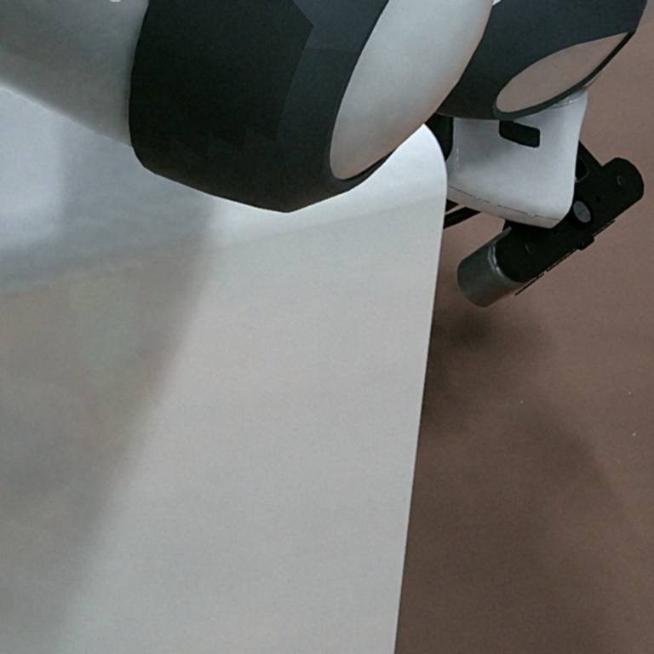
I need to know which of pixel (627,429) and pixel (236,209) is farther from the camera. Pixel (627,429).
Could you check which is nearer to the camera, pixel (111,325) or pixel (358,152)? Pixel (358,152).
camera to pixel (616,626) longer than camera to pixel (39,579)? Yes.
